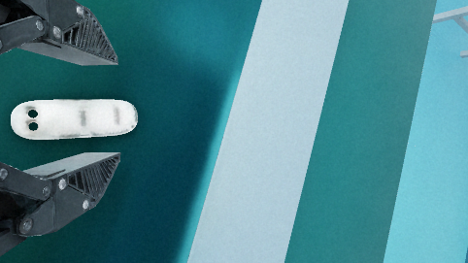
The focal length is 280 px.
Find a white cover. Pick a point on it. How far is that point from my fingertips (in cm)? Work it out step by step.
Where the fingertips would meet: at (106, 117), depth ≈ 19.9 cm
White cover: at (99, 120), depth ≈ 24.7 cm
Forward = object depth − fingertip depth = 24.7 − 19.9 = 4.8 cm
Right of the fingertips ≈ -2.2 cm
Down from the fingertips ≈ 0.3 cm
Straight-line distance = √(forward² + right² + down²) = √(4.8² + (-2.2)² + 0.3²) = 5.3 cm
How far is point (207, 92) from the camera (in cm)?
30.2
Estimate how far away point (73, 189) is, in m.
0.14
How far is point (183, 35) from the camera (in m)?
0.29
